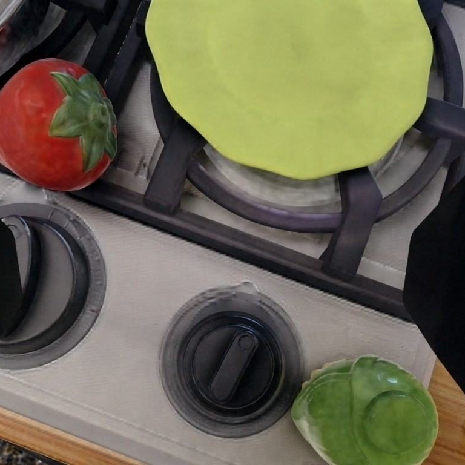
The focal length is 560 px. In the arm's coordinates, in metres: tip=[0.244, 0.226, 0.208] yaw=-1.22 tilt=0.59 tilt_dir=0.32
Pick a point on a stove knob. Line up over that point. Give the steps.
Stove knob: at (227, 378)
Going straight down, the gripper lands at: (208, 315)
Gap right in the image ≈ 0.005 m
Gap up in the image ≈ -0.020 m
Image right, in the arm's axes = (cos(yaw), sin(yaw)) = (cos(-1.22), sin(-1.22)) = (0.344, -0.939)
Image up, in the arm's axes = (-sin(yaw), cos(yaw)) = (0.939, 0.344)
Move = gap right × image right + gap up × image up = 0.005 × (0.344, -0.939) + (-0.020) × (0.939, 0.344) = (-0.017, -0.012) m
New position = tip + move = (0.244, 0.226) + (-0.017, -0.012) = (0.227, 0.214) m
Length of the move = √((-0.017)² + (-0.012)²) = 0.021 m
Lined up before the move (within 0.02 m)? 0.021 ≥ 0.02, so no
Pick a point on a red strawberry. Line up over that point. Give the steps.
Red strawberry: at (65, 135)
Going straight down, the gripper lands at: (208, 315)
Gap right in the image ≈ -0.042 m
Gap up in the image ≈ 0.049 m
Image right, in the arm's axes = (cos(yaw), sin(yaw)) = (cos(-1.22), sin(-1.22)) = (0.344, -0.939)
Image up, in the arm's axes = (-sin(yaw), cos(yaw)) = (0.939, 0.344)
Move = gap right × image right + gap up × image up = -0.042 × (0.344, -0.939) + 0.049 × (0.939, 0.344) = (0.032, 0.056) m
New position = tip + move = (0.244, 0.226) + (0.032, 0.056) = (0.276, 0.282) m
Length of the move = √(0.032² + 0.056²) = 0.064 m
Lined up before the move (within 0.02 m)? 0.064 ≥ 0.02, so no
